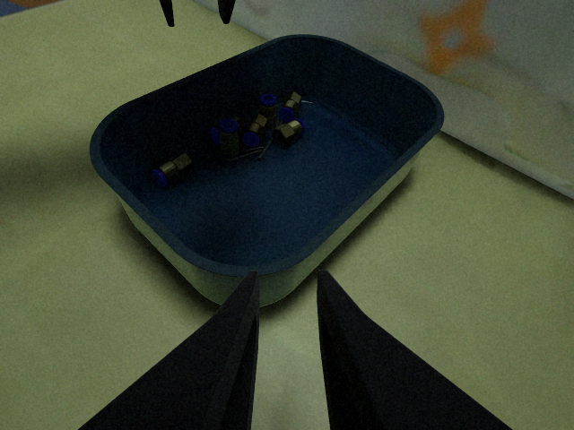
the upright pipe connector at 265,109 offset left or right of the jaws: Left 1.7 centimeters.
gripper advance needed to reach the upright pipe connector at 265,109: 22.3 centimeters.
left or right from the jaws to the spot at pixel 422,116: Right.
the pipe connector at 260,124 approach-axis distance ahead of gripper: 21.4 centimeters.
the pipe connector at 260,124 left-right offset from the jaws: Left 2.2 centimeters.
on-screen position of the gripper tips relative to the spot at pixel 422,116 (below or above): Below.
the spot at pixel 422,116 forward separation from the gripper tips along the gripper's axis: 19.6 centimeters.
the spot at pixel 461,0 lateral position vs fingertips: Right 13.9 centimeters.
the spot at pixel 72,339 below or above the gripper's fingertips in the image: Below.
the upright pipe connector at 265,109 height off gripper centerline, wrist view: Up 0.4 centimeters.
